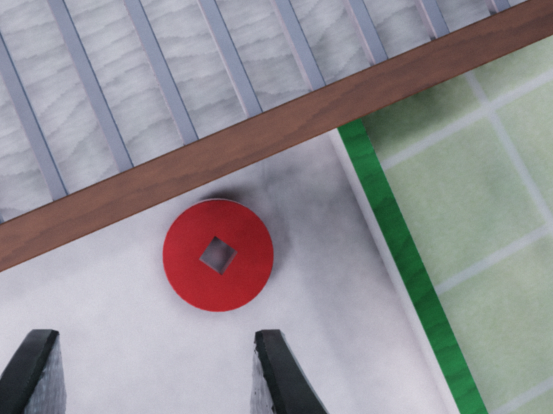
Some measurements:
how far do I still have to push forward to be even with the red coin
Looks like 39 mm.
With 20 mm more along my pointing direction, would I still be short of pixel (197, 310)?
Yes.
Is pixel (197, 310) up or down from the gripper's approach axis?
It's down in the gripper's frame.
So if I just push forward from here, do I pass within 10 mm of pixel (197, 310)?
No.
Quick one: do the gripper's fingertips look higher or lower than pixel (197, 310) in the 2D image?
In the 2D image, the gripper's fingertips appear lower than pixel (197, 310).
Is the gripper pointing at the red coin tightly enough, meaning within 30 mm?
Yes.
